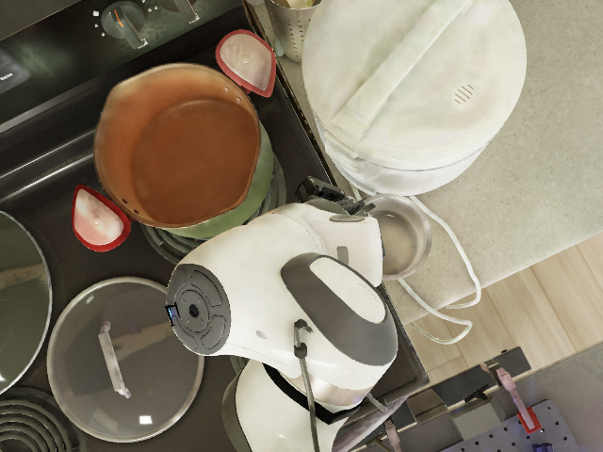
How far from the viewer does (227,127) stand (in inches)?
34.68

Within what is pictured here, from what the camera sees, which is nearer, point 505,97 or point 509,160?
point 505,97

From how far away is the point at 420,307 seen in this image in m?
0.87

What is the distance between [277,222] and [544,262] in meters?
1.45

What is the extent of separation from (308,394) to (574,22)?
0.78m

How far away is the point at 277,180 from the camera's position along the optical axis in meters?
0.88

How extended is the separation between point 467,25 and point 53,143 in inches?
24.31

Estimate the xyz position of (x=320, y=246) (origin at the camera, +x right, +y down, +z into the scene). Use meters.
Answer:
(0.017, 0.018, 0.521)

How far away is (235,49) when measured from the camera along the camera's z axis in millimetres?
740

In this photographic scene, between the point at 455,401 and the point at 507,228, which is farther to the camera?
the point at 455,401

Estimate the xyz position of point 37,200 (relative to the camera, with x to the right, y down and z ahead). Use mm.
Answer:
(-418, -41, 917)

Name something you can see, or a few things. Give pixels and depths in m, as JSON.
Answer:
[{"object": "glass pot lid", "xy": [111, 379], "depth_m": 0.811}]

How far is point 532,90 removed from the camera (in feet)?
2.95

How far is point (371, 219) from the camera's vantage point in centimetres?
52.2

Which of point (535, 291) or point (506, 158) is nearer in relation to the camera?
point (506, 158)

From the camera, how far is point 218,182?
0.87 meters

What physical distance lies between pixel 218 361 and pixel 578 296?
1.28 metres

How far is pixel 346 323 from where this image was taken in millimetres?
423
